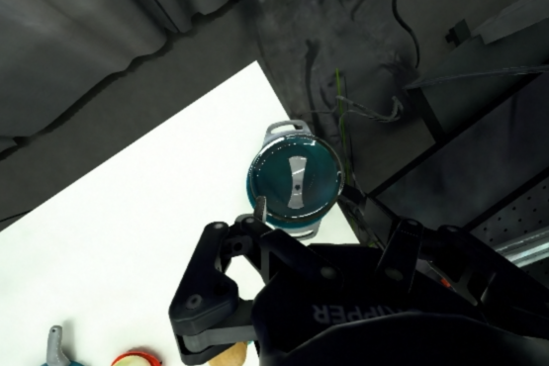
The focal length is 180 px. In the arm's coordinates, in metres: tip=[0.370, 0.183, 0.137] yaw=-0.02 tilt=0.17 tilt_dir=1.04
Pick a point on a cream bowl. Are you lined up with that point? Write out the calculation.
Cream bowl: pixel (134, 365)
Spot straight below the gripper: (302, 189)
Gap right in the picture ≈ -0.275 m
Gap up in the picture ≈ -0.330 m
Picture right, in the arm's axes = (cos(yaw), sin(yaw)) = (cos(-0.02), sin(-0.02)) = (1.000, -0.020)
Picture up, in the arm's axes = (-sin(yaw), cos(yaw)) = (0.020, 1.000)
Move = gap right × picture right + gap up × picture up = -0.275 × (1.000, -0.020) + (-0.330) × (0.020, 1.000) = (-0.282, -0.325) m
Goal = tip + move = (0.370, 0.183) + (-0.282, -0.325) = (0.088, -0.142) m
Distance to move = √((-0.282)² + (-0.325)²) = 0.430 m
Lined up (within 0.02 m)? 0.430 ≥ 0.02, so no
